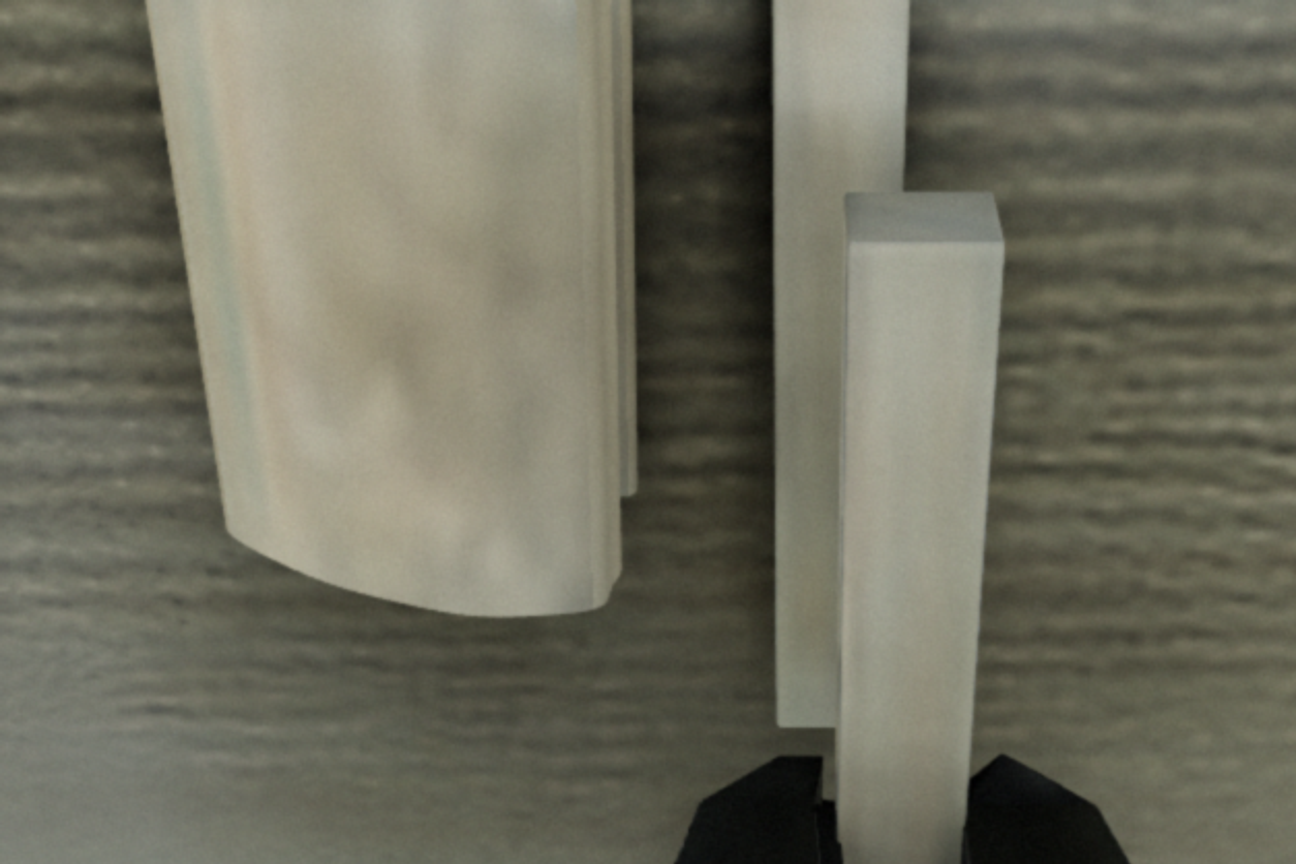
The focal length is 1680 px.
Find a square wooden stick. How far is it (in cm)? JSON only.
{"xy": [920, 346], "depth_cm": 11.2}
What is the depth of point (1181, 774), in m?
0.175
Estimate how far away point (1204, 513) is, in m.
0.160
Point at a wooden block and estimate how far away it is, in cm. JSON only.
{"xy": [464, 453], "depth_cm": 12.5}
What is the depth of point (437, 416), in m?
0.123
